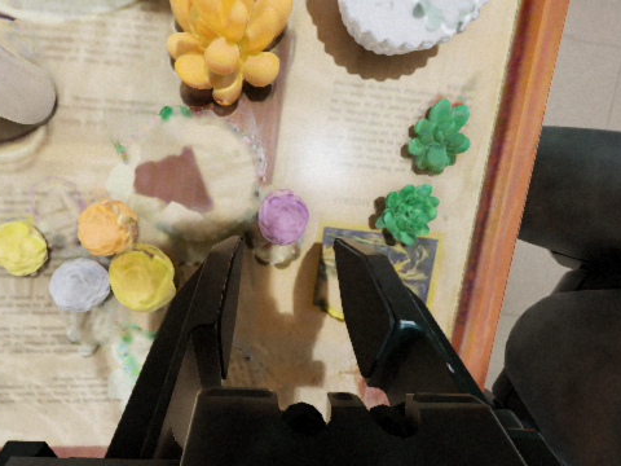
<question>Point <374, 365> or the yellow crumpled ball at <7, 250>, which one's closer?</question>
<answer>point <374, 365></answer>
<question>Given point <454, 387> and the green succulent at <440, 153>, return the one farther from the camera.</question>
<answer>the green succulent at <440, 153></answer>
<question>the depth at the large orange succulent at <212, 51> in mm?</question>
<answer>about 97 millimeters</answer>
